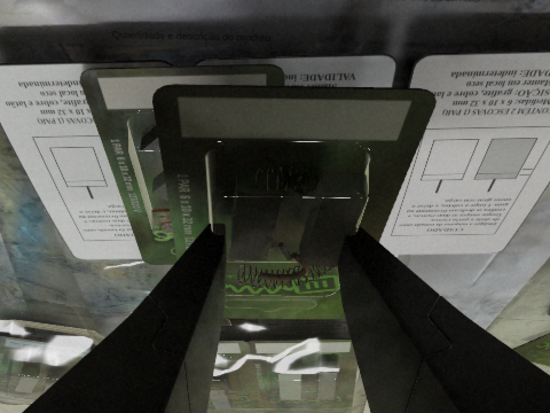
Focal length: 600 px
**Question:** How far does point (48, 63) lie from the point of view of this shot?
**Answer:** 16 cm

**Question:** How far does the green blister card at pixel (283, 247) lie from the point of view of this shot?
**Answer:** 14 cm

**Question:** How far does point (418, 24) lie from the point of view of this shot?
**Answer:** 17 cm

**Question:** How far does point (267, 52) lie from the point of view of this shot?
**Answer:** 17 cm

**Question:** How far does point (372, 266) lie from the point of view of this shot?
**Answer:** 12 cm

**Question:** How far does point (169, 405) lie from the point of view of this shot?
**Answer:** 8 cm

